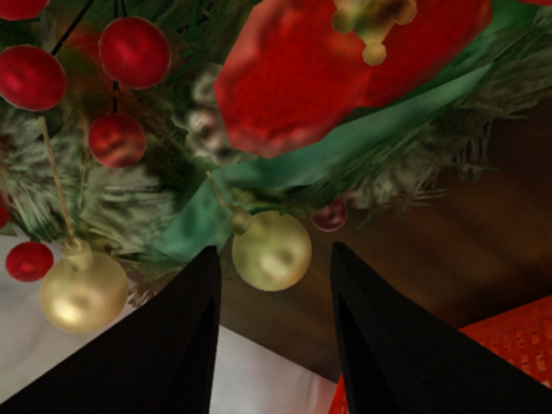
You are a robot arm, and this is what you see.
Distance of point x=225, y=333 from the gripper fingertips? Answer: 20.4cm
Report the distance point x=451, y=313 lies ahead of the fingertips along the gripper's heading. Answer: 7.0cm
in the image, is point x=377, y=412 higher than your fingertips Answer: No
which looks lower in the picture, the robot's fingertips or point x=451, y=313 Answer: Point x=451, y=313
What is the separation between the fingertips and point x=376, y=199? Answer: 4.4cm
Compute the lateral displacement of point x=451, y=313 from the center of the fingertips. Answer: Right by 10.9cm
